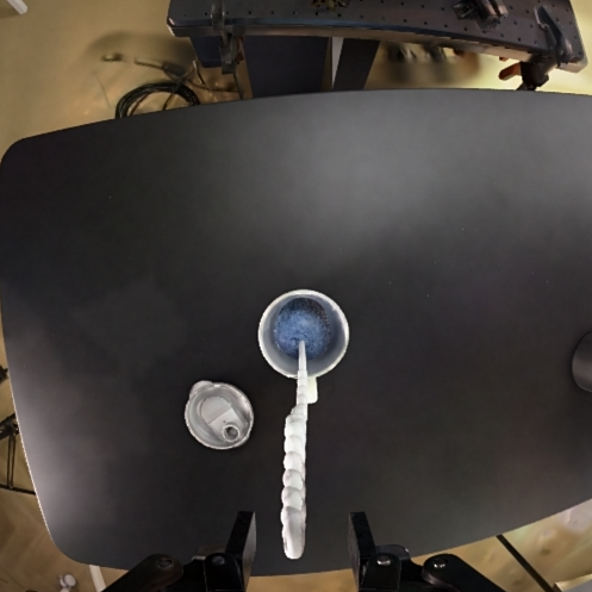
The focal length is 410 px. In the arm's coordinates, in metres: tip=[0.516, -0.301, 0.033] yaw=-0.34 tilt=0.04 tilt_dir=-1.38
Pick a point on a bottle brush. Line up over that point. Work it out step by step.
Bottle brush: pixel (305, 336)
Where the gripper would land: (300, 486)
Error right in the image ≈ 0.009 m
Error up in the image ≈ 0.055 m
Image right, in the arm's axes = (cos(yaw), sin(yaw)) = (cos(-0.34), sin(-0.34)) = (0.943, -0.333)
Image up, in the arm's axes = (-sin(yaw), cos(yaw)) = (0.333, 0.943)
Move = error right × image right + error up × image up = 0.009 × (0.943, -0.333) + 0.055 × (0.333, 0.943) = (0.027, 0.049) m
Goal = tip + move = (0.516, -0.301) + (0.027, 0.049) = (0.543, -0.252) m
Length of the move = √(0.027² + 0.049²) = 0.056 m
Lined up to begin with (within 0.02 m)? 0.056 ≥ 0.02, so no
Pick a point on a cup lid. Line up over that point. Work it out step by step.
Cup lid: pixel (206, 412)
Where the gripper would land: (300, 486)
Error right in the image ≈ -0.114 m
Error up in the image ≈ -0.058 m, ignoring height (the point only appears above the landing spot because of the viewpoint)
Image right, in the arm's axes = (cos(yaw), sin(yaw)) = (cos(-0.34), sin(-0.34)) = (0.943, -0.333)
Image up, in the arm's axes = (-sin(yaw), cos(yaw)) = (0.333, 0.943)
Move = error right × image right + error up × image up = -0.114 × (0.943, -0.333) + (-0.058) × (0.333, 0.943) = (-0.127, -0.017) m
Goal = tip + move = (0.516, -0.301) + (-0.127, -0.017) = (0.389, -0.318) m
Length of the move = √((-0.127)² + (-0.017)²) = 0.128 m
Lined up to begin with (within 0.02 m)? 0.128 ≥ 0.02, so no
